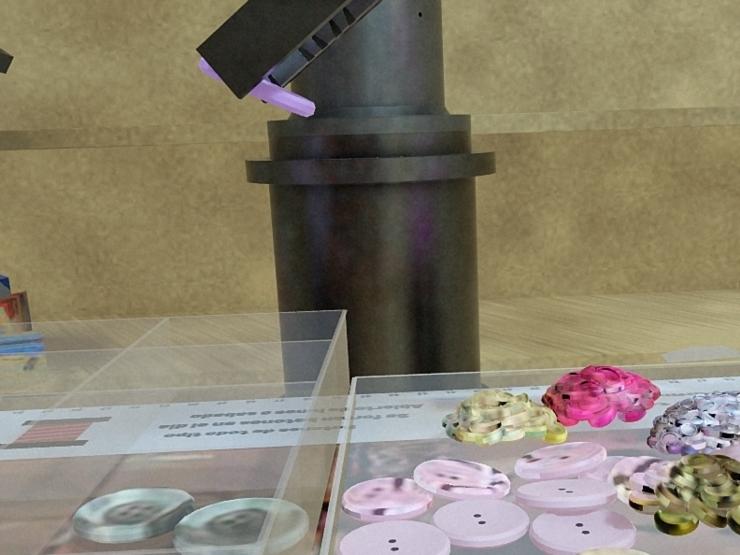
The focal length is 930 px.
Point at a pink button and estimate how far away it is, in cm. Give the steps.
Location: (590, 490)
Opposite edges: (514, 495), (617, 495)
Apparent span = 617 - 514 = 103 px
True span ≈ 2.3 cm
Depth = focal length · true span / apparent span = 930 · 2.3 / 103 = 20.8 cm
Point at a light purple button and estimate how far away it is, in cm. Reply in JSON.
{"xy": [294, 103], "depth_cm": 18.9}
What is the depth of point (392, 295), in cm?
58.1
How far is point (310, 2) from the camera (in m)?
0.175
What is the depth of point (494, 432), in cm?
25.2
